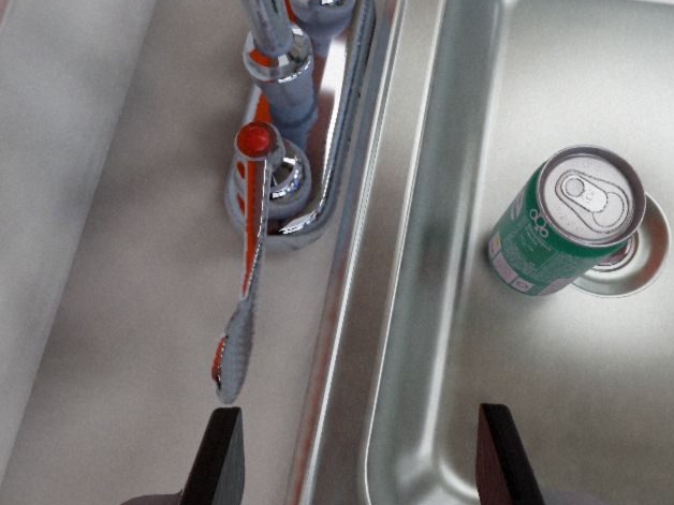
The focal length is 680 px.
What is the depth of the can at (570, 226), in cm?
33.7
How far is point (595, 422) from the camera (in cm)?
39.7
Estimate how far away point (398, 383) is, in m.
0.38
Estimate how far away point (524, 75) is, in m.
0.47
